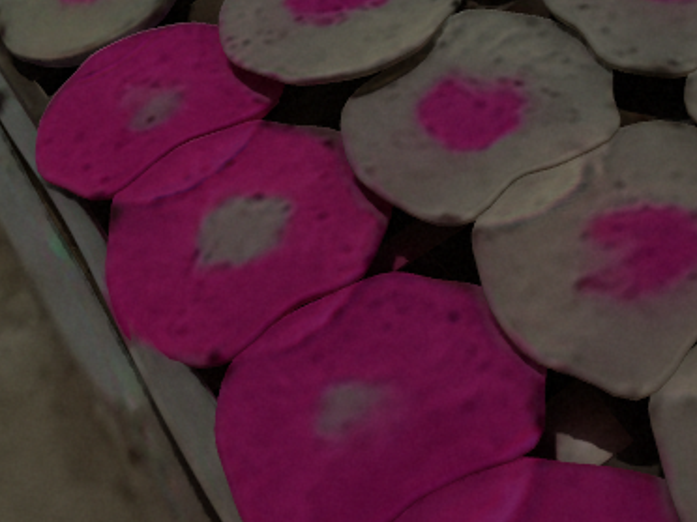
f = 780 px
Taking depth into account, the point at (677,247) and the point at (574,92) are 57 mm apart.
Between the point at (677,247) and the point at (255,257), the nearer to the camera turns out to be the point at (677,247).
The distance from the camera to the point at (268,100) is 256 mm.
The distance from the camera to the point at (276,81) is 260 mm.
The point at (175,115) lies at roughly 260 mm from the camera.
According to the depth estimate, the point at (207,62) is 272 mm from the camera.
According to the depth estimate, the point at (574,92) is 224 mm from the camera.
